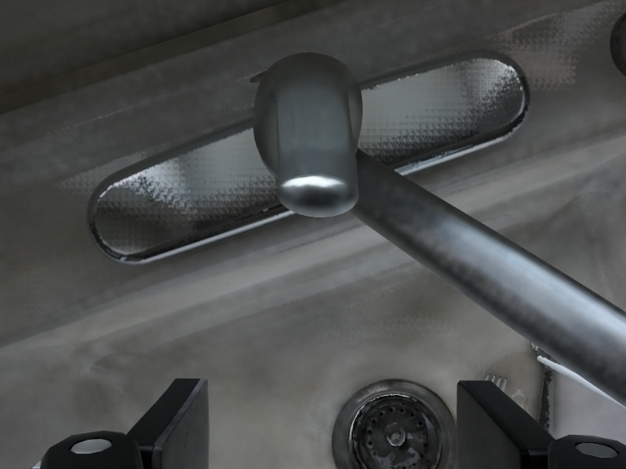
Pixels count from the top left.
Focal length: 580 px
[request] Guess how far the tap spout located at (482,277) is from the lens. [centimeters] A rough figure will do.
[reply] 22
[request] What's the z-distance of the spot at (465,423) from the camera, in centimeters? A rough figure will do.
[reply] 11
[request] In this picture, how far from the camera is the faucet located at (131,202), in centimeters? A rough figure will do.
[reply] 32
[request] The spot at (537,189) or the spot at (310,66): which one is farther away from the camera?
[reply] spot at (537,189)
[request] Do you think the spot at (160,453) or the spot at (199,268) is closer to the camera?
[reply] spot at (160,453)
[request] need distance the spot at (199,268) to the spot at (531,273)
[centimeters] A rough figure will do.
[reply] 19
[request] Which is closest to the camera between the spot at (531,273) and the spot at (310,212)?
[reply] spot at (310,212)
